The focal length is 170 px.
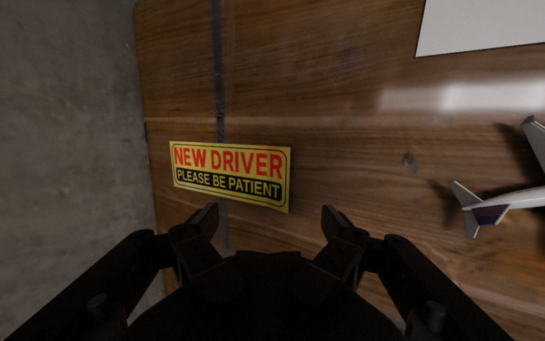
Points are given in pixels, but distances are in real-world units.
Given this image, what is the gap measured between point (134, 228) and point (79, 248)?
0.297ft

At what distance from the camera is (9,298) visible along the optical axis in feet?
0.869

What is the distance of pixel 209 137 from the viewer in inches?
12.40

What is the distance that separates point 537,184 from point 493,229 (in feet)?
0.169

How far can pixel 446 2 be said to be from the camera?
15.8cm

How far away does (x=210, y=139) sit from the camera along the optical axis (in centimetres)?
31.5

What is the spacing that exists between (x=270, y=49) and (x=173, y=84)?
8.17 inches

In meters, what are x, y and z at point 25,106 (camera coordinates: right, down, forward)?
(-0.361, -0.093, 0.255)

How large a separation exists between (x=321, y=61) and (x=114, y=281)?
0.258 meters

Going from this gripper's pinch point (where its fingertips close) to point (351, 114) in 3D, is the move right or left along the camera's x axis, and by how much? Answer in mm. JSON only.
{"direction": "right", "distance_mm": 96}

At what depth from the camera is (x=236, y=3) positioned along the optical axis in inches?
9.76

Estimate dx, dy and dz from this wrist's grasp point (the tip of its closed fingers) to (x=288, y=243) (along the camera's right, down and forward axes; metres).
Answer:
(0.027, 0.082, 0.131)

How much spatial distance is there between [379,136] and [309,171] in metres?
0.093

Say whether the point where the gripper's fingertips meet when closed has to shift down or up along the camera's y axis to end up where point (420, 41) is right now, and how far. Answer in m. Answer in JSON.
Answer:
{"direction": "up", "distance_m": 0.160}

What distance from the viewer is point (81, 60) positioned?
0.298 metres

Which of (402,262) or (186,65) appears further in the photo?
(186,65)

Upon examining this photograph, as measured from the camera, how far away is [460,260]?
0.617 ft

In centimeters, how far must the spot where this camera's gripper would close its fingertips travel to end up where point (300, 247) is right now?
15.5

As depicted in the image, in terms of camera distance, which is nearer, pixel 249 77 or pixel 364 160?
pixel 364 160

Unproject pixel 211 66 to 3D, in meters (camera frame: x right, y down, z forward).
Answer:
(-0.101, -0.170, 0.286)

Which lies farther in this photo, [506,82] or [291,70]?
[291,70]

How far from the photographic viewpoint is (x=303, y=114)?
0.769ft

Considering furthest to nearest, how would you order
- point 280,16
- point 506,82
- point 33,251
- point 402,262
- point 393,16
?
1. point 33,251
2. point 280,16
3. point 393,16
4. point 506,82
5. point 402,262

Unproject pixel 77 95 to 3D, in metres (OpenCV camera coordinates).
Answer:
(-0.334, -0.128, 0.299)

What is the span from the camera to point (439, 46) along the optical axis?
16.4 cm

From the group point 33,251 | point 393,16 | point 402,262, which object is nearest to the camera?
point 402,262

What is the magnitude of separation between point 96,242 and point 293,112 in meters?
0.452
